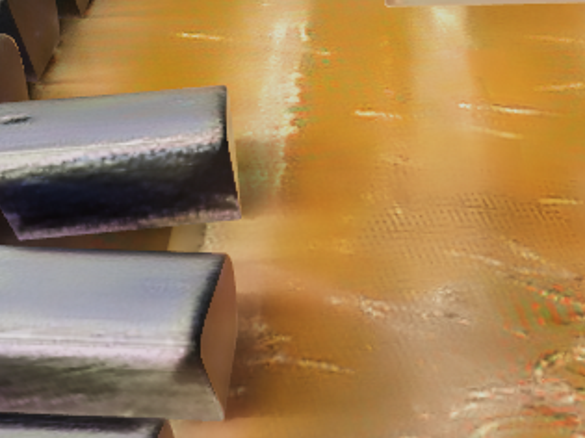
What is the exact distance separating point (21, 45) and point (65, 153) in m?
0.086

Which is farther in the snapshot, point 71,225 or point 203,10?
point 203,10

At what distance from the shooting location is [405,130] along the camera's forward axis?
30.0cm

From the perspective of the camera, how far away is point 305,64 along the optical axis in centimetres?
33.2

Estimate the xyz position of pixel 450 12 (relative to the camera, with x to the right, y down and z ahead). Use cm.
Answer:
(5.9, -7.8, 35.0)

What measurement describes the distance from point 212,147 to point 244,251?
0.107ft

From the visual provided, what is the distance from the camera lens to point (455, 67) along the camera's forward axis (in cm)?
32.4

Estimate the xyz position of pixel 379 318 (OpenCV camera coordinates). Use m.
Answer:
(0.023, 0.026, 0.244)

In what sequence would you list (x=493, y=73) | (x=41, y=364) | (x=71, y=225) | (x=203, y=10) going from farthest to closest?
(x=203, y=10) → (x=493, y=73) → (x=71, y=225) → (x=41, y=364)

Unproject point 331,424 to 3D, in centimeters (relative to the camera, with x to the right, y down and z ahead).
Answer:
(0.9, 4.8, 22.2)

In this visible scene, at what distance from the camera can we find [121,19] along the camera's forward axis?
1.188ft

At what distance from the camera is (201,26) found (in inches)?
13.95

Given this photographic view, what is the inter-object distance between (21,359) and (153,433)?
3.8 centimetres

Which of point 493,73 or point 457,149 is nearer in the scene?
point 457,149

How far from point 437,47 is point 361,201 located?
85 millimetres

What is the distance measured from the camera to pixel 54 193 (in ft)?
0.860

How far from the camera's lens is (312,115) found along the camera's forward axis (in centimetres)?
31.0

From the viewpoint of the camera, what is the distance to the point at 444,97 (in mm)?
312

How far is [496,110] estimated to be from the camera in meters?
0.305

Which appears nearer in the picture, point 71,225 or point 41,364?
point 41,364

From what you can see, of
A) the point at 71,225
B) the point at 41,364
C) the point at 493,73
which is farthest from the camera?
the point at 493,73

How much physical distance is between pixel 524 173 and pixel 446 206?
0.093 ft

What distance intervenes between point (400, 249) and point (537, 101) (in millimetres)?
83
